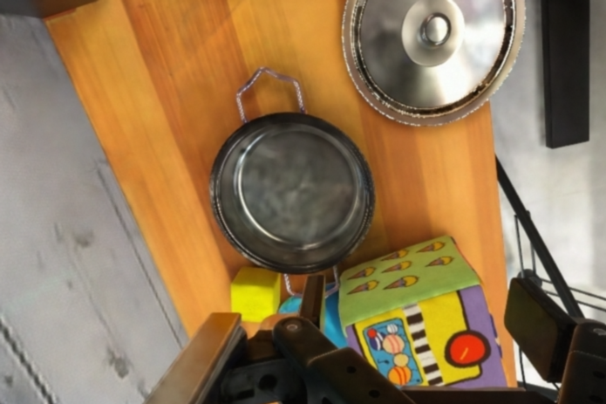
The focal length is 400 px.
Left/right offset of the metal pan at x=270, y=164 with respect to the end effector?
Should be 7.7 cm left.
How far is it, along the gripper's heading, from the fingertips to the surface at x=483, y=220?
Looks like 11.1 cm.
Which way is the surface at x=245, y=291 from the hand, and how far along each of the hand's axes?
9.5 cm left, 4.7 cm down and 8.9 cm forward, gripper frame.
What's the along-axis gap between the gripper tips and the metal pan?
About 11.2 cm along the axis.
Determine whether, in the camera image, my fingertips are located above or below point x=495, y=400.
In the camera image, the fingertips are above point x=495, y=400.
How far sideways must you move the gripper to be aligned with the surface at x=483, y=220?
Around 6.5 cm right.
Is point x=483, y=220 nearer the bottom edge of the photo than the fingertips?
No.
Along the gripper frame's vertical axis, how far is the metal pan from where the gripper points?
Roughly 3.4 cm up.
